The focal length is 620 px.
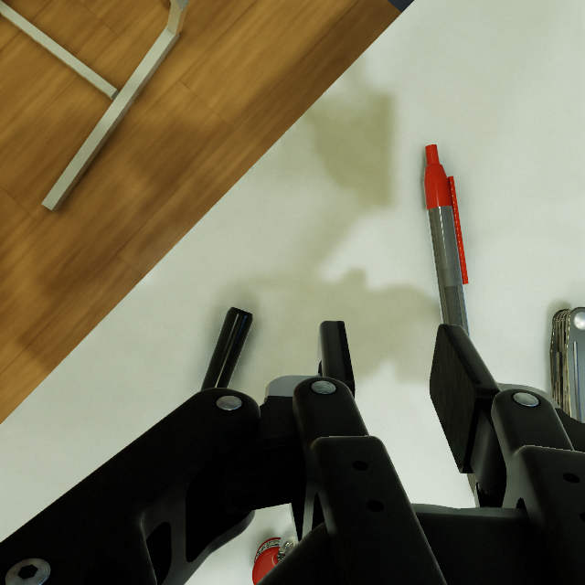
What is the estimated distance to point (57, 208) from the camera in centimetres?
98.2

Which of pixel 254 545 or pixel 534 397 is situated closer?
pixel 534 397

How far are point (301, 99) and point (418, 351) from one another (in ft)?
2.712

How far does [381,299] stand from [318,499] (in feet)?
0.527

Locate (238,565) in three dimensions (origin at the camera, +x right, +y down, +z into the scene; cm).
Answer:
(-2.1, 10.8, 24.4)

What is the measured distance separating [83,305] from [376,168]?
80.6cm

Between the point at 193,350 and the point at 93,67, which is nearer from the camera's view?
the point at 193,350

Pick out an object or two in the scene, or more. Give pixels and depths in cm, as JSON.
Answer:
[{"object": "red gray pen", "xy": [440, 221], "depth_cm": 24.7}]

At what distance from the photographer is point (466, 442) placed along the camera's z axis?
13.6cm

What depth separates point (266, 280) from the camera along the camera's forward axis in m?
0.254

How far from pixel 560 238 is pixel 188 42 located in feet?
2.938

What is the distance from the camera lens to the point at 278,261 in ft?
0.836

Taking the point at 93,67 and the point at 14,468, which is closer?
the point at 14,468

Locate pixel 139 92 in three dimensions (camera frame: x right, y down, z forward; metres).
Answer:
(-0.248, -0.323, 1.002)

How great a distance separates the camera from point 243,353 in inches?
9.90

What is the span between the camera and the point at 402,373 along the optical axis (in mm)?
251

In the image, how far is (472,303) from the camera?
254 millimetres

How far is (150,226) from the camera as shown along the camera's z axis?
0.986m
